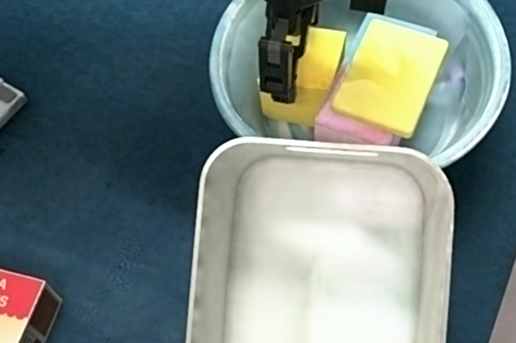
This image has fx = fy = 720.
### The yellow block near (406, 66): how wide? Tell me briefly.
7.3 cm wide.

